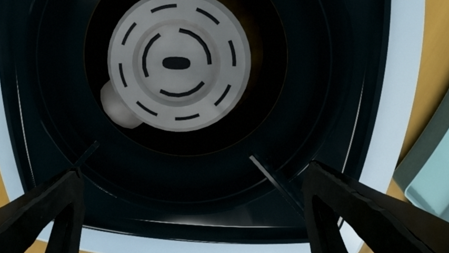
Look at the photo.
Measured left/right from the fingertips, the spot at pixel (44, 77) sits 7cm left.
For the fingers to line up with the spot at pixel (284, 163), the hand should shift 4cm right.
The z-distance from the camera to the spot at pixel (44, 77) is 12cm.
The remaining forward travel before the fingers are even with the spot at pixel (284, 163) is 2cm.
